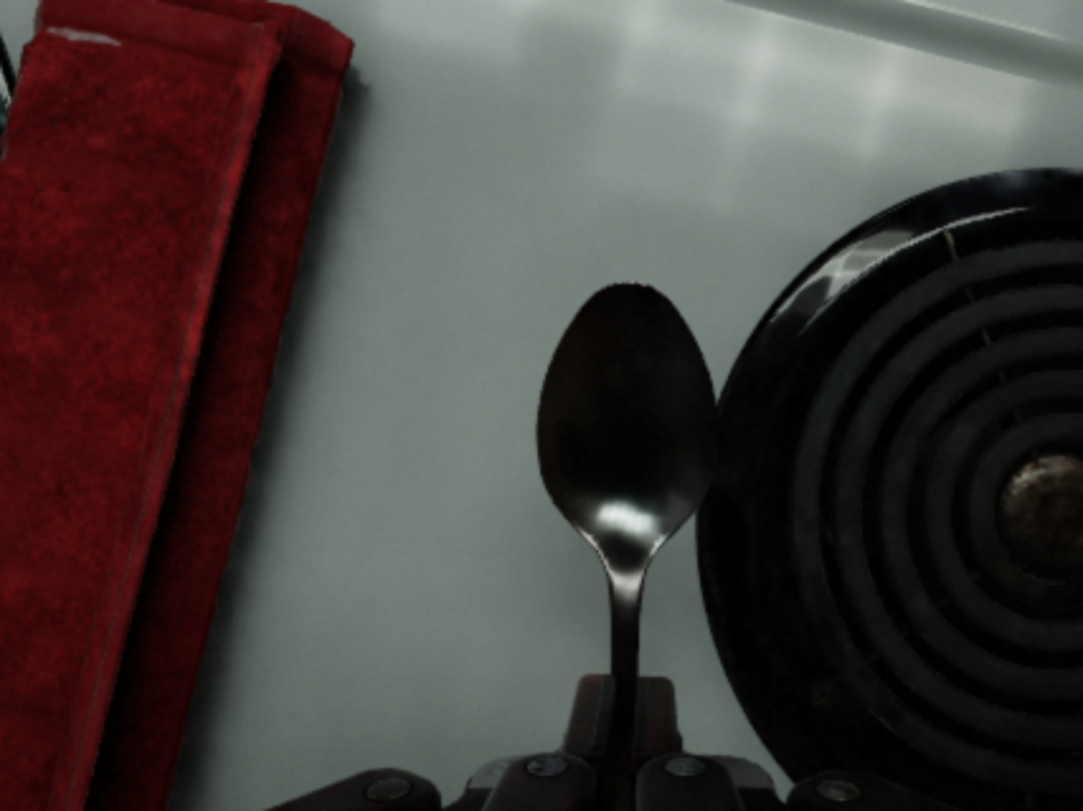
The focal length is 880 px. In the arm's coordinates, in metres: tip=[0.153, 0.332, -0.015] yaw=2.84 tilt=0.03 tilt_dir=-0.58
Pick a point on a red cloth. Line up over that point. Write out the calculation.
Red cloth: at (8, 741)
Spot straight below the gripper: (639, 622)
Gap right in the image ≈ -0.146 m
Gap up in the image ≈ -0.021 m
Image right, in the arm's axes = (cos(yaw), sin(yaw)) = (cos(2.84), sin(2.84)) = (-0.955, 0.297)
Image up, in the arm's axes = (-sin(yaw), cos(yaw)) = (-0.297, -0.955)
Move = gap right × image right + gap up × image up = -0.146 × (-0.955, 0.297) + (-0.021) × (-0.297, -0.955) = (0.146, -0.023) m
Goal = tip + move = (0.153, 0.332) + (0.146, -0.023) = (0.299, 0.309) m
Distance to move = √(0.146² + (-0.023)²) = 0.148 m
Lined up already (within 0.02 m)? 0.148 ≥ 0.02, so no
